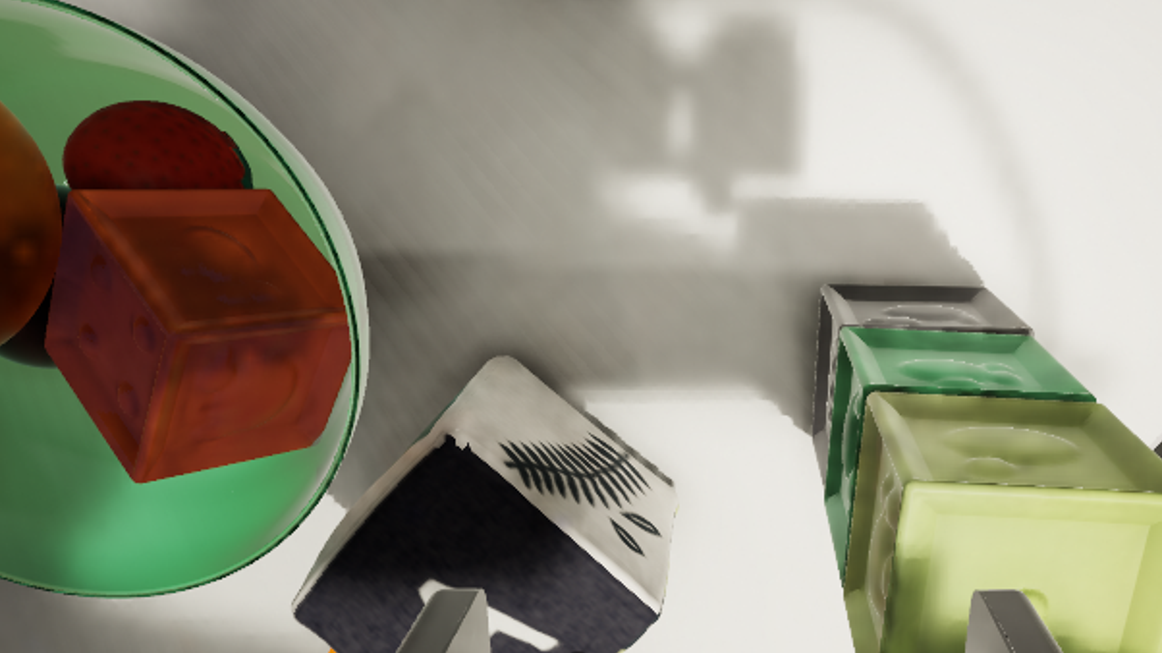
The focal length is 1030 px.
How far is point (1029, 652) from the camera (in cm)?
12.0
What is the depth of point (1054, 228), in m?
0.33
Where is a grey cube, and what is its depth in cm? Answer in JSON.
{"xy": [973, 313], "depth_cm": 31.2}
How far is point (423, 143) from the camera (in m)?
0.32
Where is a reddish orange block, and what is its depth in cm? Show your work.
Location: (178, 292)
Edges: (197, 189), (197, 471)
Apparent size = 471 − 189 = 282 px
True size ≈ 7.5 cm
Depth = focal length × true size / apparent size = 1030 × 7.5 / 282 = 27.4 cm
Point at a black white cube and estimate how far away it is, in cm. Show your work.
Location: (439, 514)
Edges: (374, 485), (632, 645)
Apparent size = √((632 − 374)² + (645 − 485)²) = 304 px
True size ≈ 8.3 cm
Depth = focal length × true size / apparent size = 1030 × 8.3 / 304 = 28.1 cm
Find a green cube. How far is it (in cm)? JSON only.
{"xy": [985, 368], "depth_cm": 26.0}
